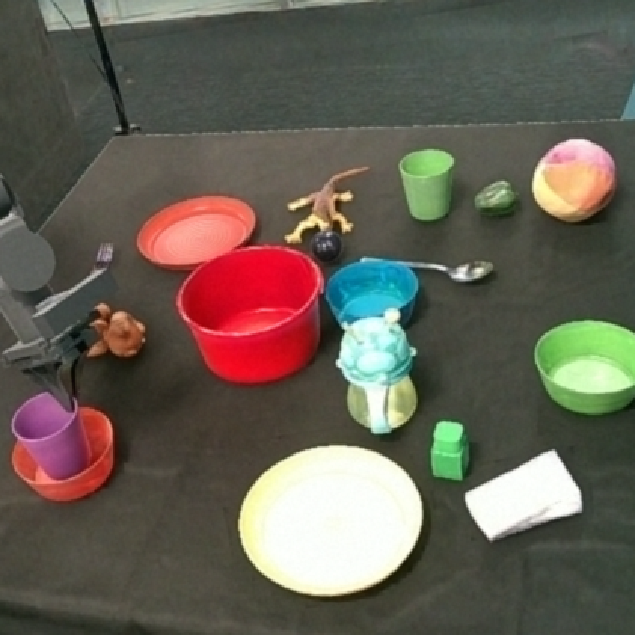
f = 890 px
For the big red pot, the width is 16.6 cm.
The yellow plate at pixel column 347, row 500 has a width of 18.1 cm.
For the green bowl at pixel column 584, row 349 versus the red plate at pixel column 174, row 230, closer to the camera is the green bowl.
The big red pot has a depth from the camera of 119.7 cm.
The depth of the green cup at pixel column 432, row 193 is 125.3 cm.
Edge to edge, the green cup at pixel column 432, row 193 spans 6.4 cm.
